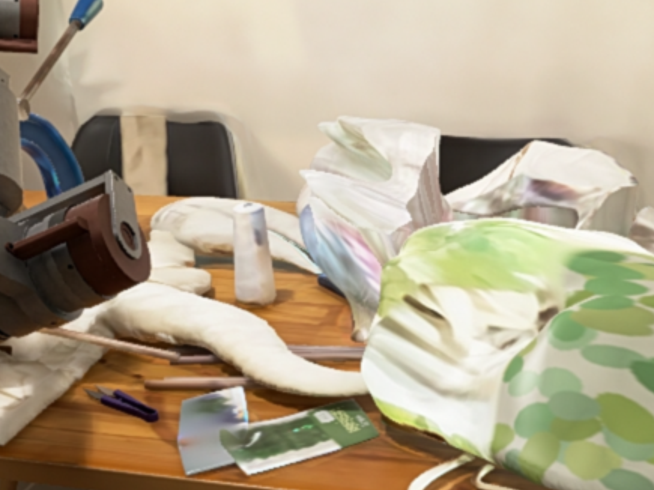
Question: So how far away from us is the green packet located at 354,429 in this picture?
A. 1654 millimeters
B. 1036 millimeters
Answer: B.

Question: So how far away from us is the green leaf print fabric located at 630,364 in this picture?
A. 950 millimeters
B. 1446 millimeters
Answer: A.

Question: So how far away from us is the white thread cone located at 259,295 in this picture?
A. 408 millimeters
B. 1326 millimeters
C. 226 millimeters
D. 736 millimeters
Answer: B.

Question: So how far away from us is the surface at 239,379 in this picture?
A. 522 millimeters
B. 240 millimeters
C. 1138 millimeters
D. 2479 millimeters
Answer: C.

